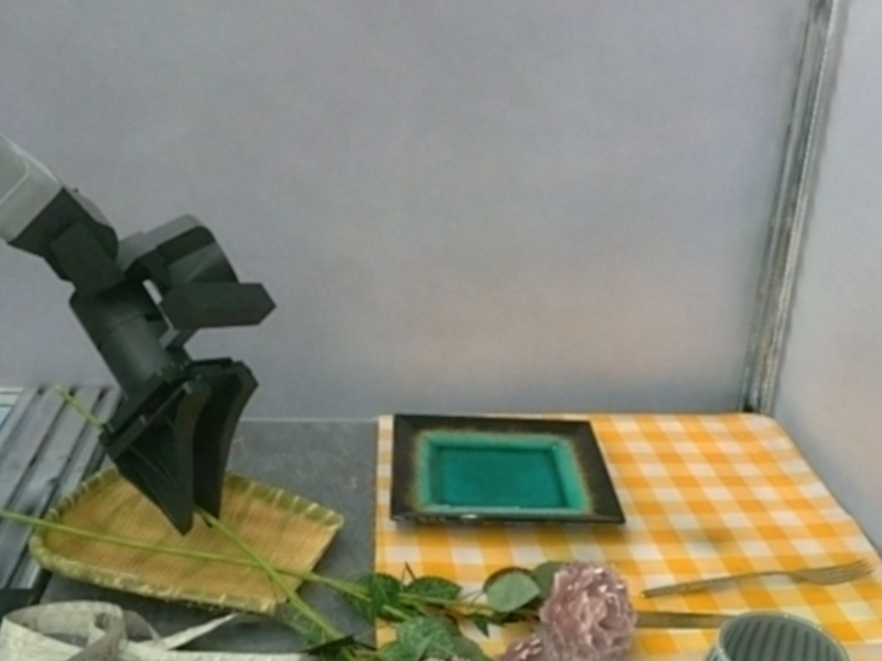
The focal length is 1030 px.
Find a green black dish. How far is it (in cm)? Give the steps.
Location: (440, 468)
Endpoints: (391, 466), (609, 474)
Apparent span = √((609 − 391)² + (474 − 466)²) = 218 px
Physical span ≈ 20.7 cm
Depth = focal length × physical span / apparent span = 1030 × 20.7 / 218 = 97.8 cm
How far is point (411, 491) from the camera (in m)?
0.927
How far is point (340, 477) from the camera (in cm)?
97.8
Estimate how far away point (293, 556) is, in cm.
83.1
